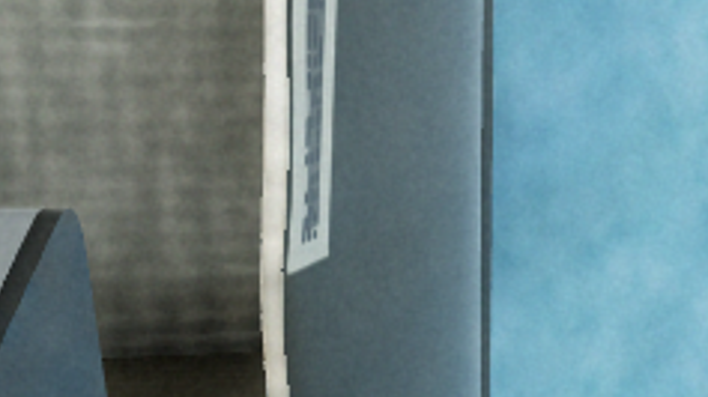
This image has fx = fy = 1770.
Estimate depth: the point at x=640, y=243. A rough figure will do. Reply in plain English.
Depth: 0.32 m.
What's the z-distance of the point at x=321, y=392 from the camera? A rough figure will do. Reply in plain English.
0.15 m, roughly.
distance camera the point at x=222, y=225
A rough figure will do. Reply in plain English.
The point at x=222, y=225 sits about 0.31 m away.
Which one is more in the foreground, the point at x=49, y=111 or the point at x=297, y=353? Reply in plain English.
The point at x=297, y=353, it seems.
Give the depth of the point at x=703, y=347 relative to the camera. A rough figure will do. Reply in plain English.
The camera is 0.32 m from the point at x=703, y=347.
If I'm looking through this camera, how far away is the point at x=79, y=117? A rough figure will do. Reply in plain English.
It's 0.30 m away.
